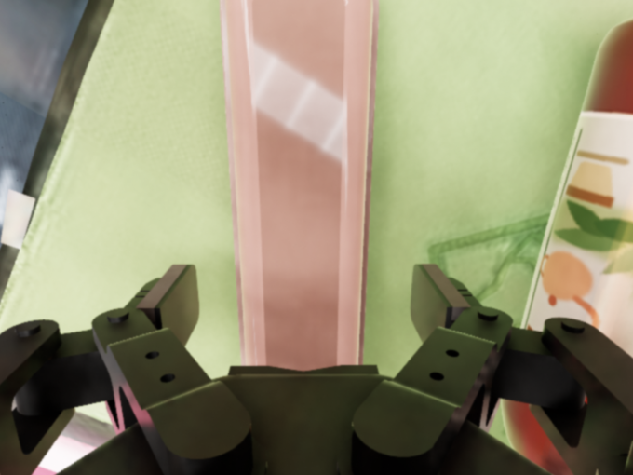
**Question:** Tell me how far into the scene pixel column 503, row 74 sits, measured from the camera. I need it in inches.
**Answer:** It's roughly 6.0 in from the lens.

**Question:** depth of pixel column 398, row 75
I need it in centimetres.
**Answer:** Roughly 15.3 cm.

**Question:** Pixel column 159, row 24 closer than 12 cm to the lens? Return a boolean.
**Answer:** false

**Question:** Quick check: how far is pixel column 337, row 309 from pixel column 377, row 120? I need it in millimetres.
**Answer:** It's about 70 mm.

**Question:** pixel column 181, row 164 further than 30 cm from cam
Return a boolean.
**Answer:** false

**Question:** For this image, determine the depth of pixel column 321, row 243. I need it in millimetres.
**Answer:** Looks like 144 mm.

